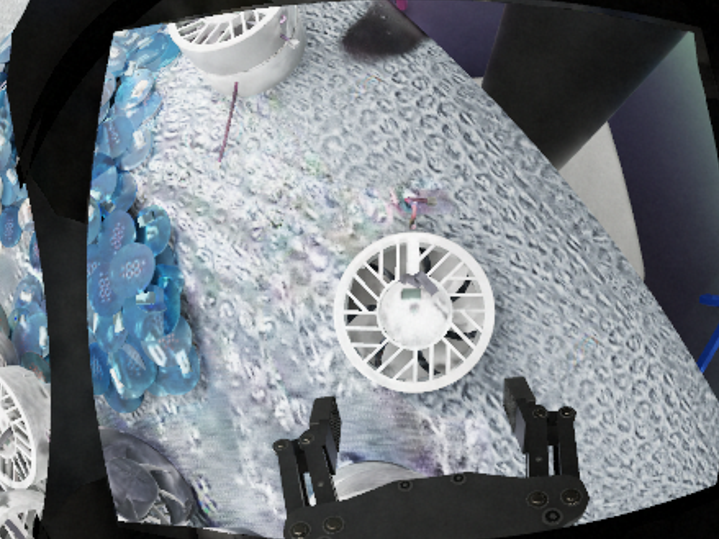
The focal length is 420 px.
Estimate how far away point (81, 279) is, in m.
0.014
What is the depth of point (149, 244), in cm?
22.4
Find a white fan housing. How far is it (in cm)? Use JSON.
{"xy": [413, 305], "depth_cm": 19.9}
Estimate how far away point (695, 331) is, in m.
0.912
